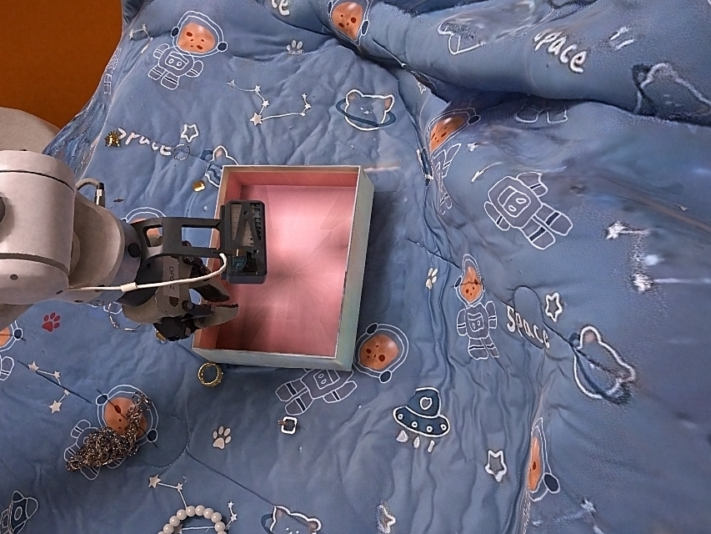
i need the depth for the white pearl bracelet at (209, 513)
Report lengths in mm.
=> 933 millimetres.
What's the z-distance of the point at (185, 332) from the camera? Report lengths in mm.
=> 859 millimetres.
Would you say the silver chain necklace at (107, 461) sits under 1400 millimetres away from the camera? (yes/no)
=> Yes.
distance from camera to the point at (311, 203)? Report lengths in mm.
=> 1023 millimetres.
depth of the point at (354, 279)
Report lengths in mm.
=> 956 millimetres.
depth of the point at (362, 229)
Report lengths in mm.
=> 977 millimetres.
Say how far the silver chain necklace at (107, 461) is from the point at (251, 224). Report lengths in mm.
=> 338 millimetres.
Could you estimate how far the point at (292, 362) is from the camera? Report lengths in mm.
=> 948 millimetres.
